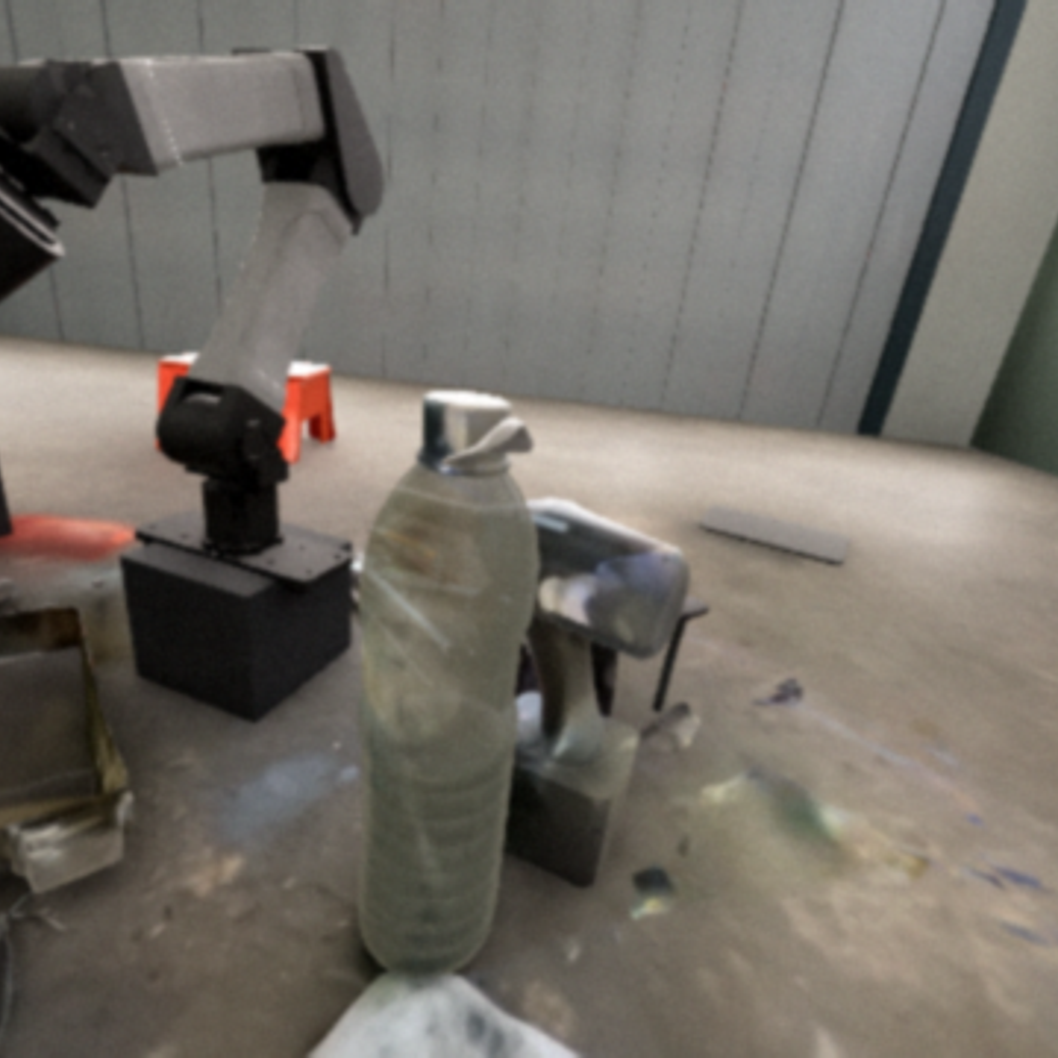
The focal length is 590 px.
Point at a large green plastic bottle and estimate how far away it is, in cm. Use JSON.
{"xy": [477, 539], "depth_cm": 25.0}
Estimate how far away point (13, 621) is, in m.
0.541
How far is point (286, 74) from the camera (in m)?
0.447
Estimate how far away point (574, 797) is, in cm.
38.8
